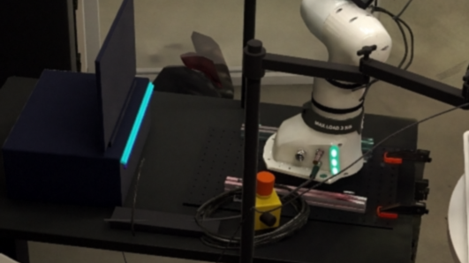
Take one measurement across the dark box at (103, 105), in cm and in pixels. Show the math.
Actual size ≈ 27.6 cm
Opposite edges: (37, 82), (150, 121)
Apparent size = √((150 - 37)² + (121 - 82)²) = 120 px
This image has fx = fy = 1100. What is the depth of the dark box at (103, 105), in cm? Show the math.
Depth = focal length · actual size / apparent size = 1100 · 27.6 / 120 = 253.0 cm
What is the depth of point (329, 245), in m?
2.28
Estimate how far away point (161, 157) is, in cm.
252.4
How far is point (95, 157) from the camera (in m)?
2.28
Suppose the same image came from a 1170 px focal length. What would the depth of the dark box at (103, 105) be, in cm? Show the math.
Depth = focal length · actual size / apparent size = 1170 · 27.6 / 120 = 269.1 cm
